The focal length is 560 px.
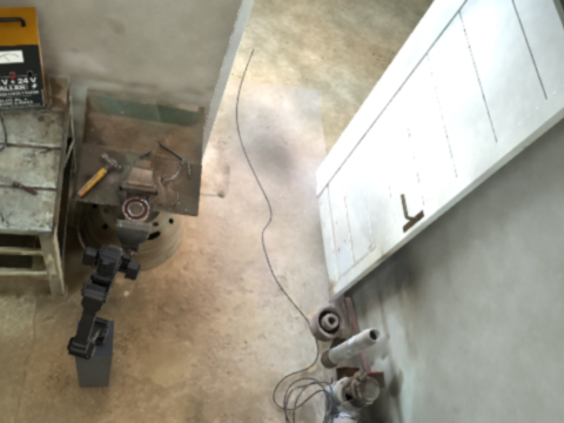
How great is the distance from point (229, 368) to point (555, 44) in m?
2.178

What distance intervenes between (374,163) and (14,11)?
1.780m

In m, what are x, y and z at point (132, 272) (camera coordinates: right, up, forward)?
(-0.498, -0.201, 1.833)

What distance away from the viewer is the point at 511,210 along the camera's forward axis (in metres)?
2.049

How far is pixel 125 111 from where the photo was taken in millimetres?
2490

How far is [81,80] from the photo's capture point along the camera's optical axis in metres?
2.581

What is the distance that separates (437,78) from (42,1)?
1.630 metres

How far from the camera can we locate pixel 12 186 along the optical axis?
2.226 metres

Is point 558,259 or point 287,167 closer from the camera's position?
point 558,259

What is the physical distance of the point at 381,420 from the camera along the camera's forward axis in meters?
2.878

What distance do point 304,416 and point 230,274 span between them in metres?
0.886

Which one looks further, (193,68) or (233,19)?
(193,68)

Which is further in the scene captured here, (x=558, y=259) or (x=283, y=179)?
(x=283, y=179)

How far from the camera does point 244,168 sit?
3.607 m

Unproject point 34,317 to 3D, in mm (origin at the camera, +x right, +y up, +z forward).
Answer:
(-1278, -550, 2835)

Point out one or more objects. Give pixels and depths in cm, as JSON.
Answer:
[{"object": "silver ball bearing", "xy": [139, 201], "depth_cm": 214.5}, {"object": "yellow handled hammer", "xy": [113, 165], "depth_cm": 230.0}]

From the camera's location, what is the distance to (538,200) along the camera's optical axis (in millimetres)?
1925

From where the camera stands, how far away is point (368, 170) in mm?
2962
